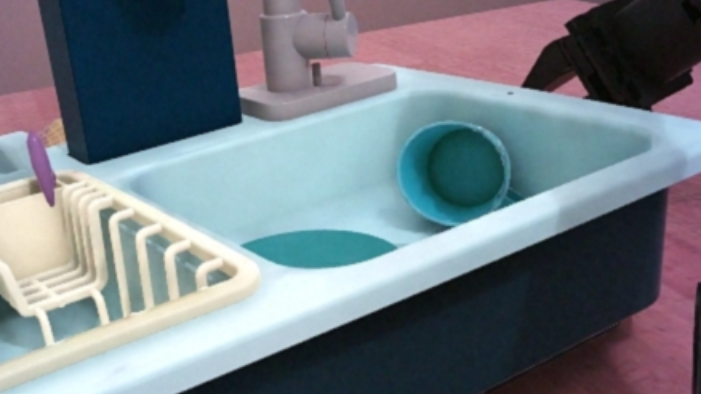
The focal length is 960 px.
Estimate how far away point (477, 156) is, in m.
0.52
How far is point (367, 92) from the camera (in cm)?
54.9
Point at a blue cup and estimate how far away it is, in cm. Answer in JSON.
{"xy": [450, 180], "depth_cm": 52.8}
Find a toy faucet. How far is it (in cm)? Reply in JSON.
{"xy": [308, 96], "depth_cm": 52.8}
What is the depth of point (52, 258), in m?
0.45
